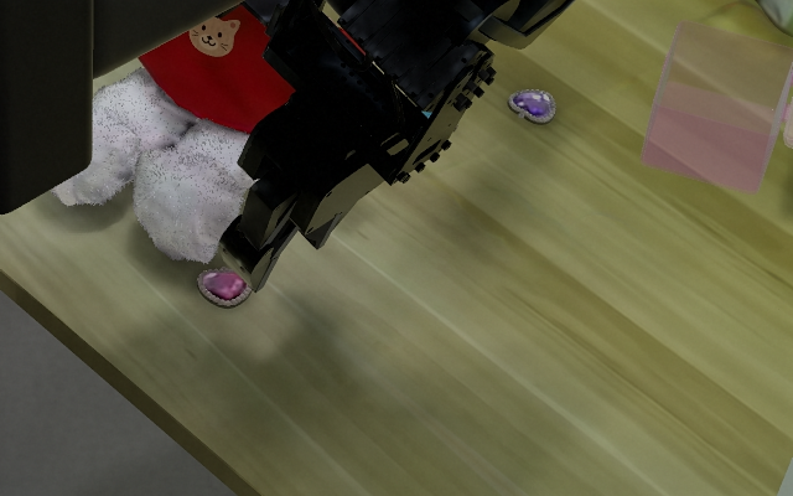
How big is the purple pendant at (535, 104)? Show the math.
Real size ≈ 3.3 cm
Opposite edges: (511, 94), (555, 114)
Size in pixels = √((555 − 511)² + (114 − 94)²) = 48 px
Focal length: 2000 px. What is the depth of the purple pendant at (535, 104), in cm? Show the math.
Depth = focal length × real size ÷ size in pixels = 2000 × 3.3 ÷ 48 = 137.5 cm
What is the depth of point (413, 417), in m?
1.139
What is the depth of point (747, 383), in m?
1.186
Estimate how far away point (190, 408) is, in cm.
112.6
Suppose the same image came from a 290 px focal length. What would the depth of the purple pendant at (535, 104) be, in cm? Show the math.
Depth = focal length × real size ÷ size in pixels = 290 × 3.3 ÷ 48 = 19.9 cm
